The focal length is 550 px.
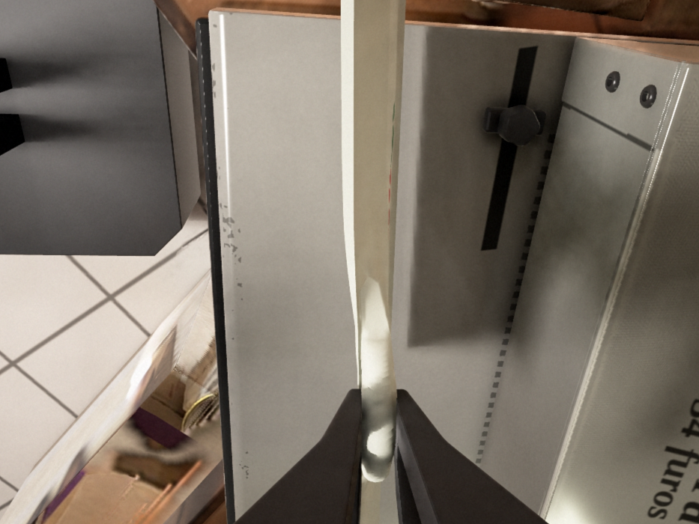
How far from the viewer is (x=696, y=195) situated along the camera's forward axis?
0.205 meters

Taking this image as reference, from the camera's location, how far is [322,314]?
326 mm

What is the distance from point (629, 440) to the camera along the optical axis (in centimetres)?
26.0

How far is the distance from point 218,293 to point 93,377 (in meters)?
1.402

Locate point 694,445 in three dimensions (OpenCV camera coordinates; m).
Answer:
(0.168, 0.089, 0.264)

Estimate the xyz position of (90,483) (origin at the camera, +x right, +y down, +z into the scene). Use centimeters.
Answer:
(-51.0, 43.6, 109.4)

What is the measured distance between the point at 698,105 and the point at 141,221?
1.060 metres

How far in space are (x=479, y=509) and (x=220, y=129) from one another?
23.3 cm

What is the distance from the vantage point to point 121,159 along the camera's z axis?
3.443 ft

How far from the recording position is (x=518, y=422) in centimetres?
31.5

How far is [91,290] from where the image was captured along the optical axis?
1.437m

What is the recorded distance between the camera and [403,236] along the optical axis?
0.306 meters

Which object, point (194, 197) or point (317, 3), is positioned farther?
point (194, 197)

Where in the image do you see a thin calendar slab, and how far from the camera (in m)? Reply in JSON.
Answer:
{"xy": [362, 122], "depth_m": 0.129}

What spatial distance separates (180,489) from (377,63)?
3.766 ft

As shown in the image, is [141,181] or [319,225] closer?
[319,225]

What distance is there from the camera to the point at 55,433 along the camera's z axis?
1.643m

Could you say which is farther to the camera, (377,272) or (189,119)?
(189,119)
